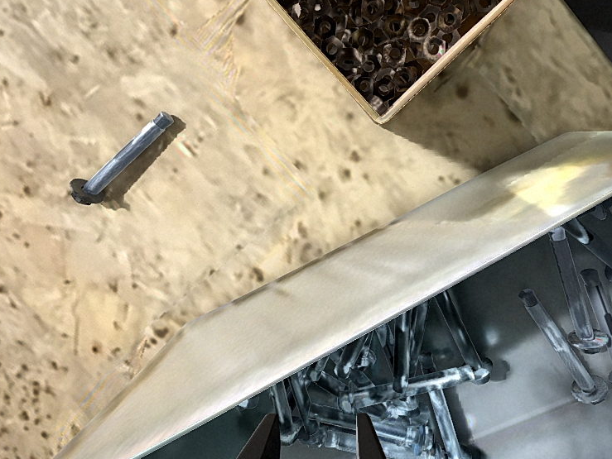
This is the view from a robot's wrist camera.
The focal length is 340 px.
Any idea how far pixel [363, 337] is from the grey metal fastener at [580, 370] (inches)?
approx. 5.8 in
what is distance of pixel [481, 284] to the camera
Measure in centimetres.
approx. 22.4 cm
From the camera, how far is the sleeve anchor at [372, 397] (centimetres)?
approx. 22.1 cm
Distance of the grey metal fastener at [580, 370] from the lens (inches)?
approx. 8.4 in
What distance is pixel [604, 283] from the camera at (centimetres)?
approx. 20.7 cm
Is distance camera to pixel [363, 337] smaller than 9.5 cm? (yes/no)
no
